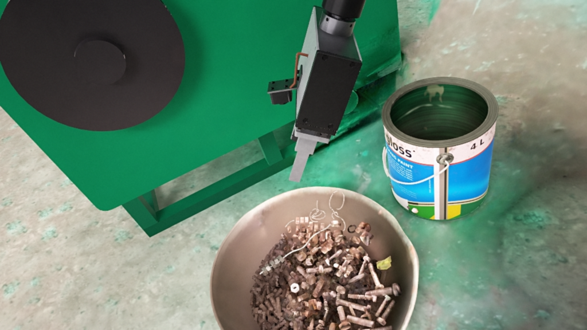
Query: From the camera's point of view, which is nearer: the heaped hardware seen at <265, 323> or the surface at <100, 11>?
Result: Going with the surface at <100, 11>.
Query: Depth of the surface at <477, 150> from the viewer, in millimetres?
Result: Somewhere near 632 millimetres.
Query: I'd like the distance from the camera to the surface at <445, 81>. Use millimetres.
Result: 721 millimetres or so.
